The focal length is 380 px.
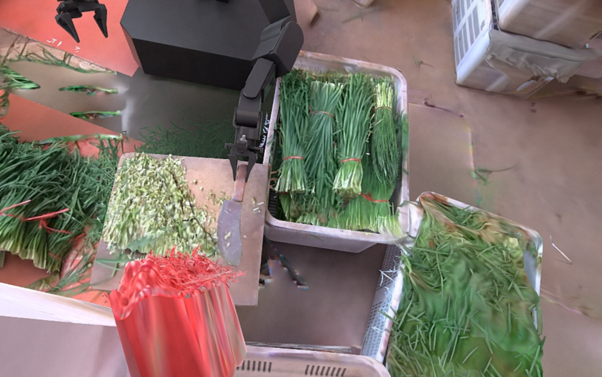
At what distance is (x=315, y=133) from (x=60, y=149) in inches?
36.91

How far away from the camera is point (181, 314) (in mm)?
568

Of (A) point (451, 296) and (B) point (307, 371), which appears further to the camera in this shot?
(A) point (451, 296)

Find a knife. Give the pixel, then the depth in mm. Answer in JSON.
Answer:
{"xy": [231, 214], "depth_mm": 1020}

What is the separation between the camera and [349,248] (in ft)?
4.63

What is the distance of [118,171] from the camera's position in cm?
110.4

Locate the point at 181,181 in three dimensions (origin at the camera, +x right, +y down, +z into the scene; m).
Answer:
(-0.350, -0.021, 1.115)

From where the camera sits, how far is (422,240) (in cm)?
117.5

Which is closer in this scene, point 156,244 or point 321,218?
point 156,244

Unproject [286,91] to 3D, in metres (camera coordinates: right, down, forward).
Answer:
(-0.048, -0.327, 1.282)

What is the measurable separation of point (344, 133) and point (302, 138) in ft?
0.45

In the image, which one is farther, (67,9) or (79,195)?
(79,195)

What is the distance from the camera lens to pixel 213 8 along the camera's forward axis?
153.9cm

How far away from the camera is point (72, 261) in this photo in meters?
1.34

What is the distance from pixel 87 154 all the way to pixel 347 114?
3.349 ft

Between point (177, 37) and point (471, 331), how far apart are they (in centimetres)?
141.8

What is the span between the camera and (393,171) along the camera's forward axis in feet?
3.92

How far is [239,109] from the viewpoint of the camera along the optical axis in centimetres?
102.6
